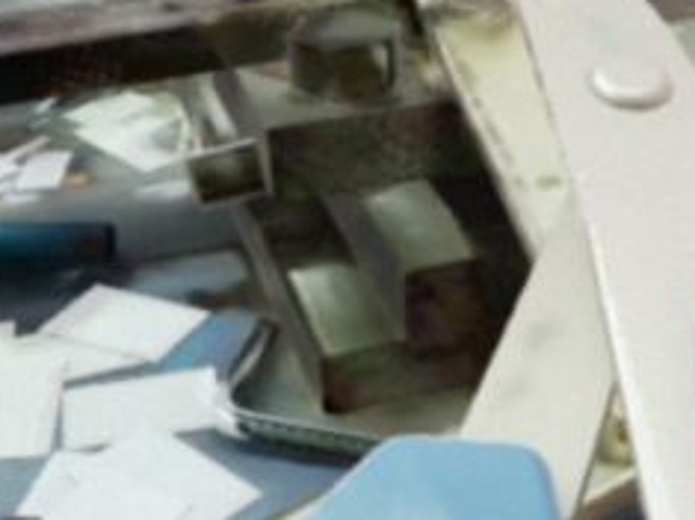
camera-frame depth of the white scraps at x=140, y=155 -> About 13.0 inches
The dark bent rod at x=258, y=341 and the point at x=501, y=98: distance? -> About 2.5 inches
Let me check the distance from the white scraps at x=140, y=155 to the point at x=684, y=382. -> About 9.5 inches
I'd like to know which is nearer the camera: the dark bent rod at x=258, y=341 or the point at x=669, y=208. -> The point at x=669, y=208
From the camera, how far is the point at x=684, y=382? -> About 4.0 inches
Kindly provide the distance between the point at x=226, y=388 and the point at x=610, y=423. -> About 3.5 inches
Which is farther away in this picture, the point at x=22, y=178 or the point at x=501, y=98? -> The point at x=22, y=178
